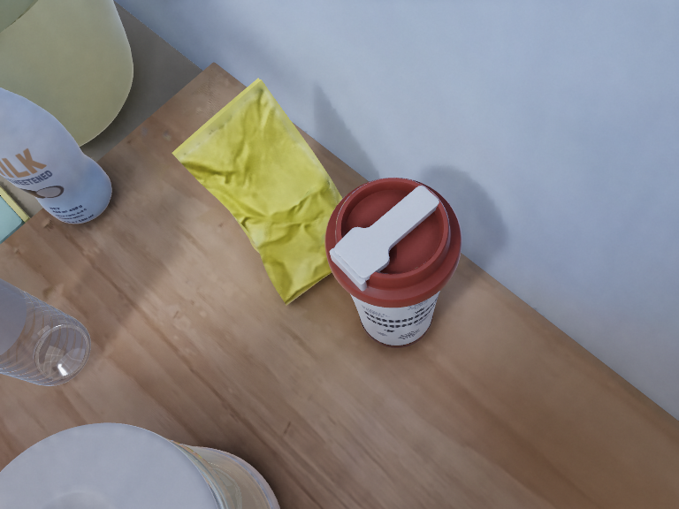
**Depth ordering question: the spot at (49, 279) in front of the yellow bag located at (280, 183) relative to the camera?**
no

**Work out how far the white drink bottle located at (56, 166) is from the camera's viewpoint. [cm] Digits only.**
50.9

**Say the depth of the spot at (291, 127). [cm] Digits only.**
44.8

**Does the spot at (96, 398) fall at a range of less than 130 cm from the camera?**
yes

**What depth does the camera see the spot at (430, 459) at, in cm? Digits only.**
47.6

